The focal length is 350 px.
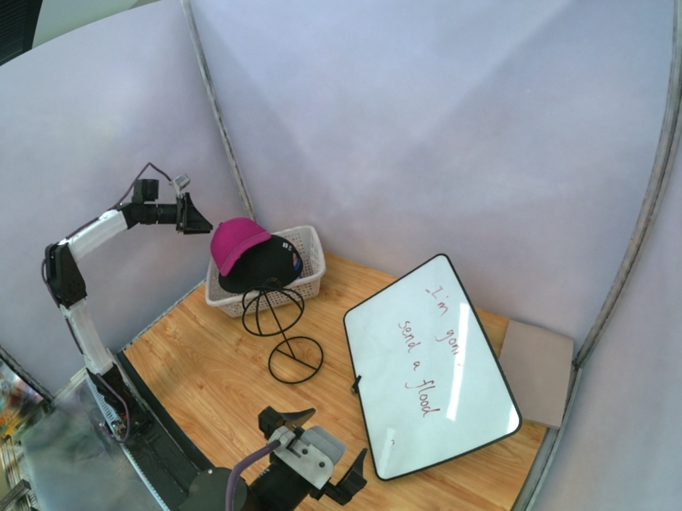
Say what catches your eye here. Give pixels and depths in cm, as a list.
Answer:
- whiteboard (412, 358): 67.4 cm
- black wire hat stand (262, 289): 70.0 cm
- pink hat (236, 233): 89.8 cm

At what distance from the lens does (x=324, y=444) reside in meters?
0.285

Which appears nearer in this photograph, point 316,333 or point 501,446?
point 501,446

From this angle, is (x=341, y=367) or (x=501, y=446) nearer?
(x=501, y=446)

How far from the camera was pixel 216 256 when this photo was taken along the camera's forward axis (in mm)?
913

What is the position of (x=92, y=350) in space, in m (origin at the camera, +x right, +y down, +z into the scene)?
(-0.582, 0.223, 0.650)

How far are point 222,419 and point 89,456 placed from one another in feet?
1.395

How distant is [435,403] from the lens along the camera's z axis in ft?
1.945

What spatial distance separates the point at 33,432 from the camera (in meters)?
0.695

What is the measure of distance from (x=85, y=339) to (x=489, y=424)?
85.6 centimetres

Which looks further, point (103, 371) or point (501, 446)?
point (103, 371)

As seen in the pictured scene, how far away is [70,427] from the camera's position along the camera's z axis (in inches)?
28.28

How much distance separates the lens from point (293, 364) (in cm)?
83.5

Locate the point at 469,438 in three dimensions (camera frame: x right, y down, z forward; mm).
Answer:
(222, 317, 517)

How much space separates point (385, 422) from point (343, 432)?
0.102 metres

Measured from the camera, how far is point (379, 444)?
61.6cm

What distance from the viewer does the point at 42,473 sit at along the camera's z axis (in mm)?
589

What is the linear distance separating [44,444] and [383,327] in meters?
1.077
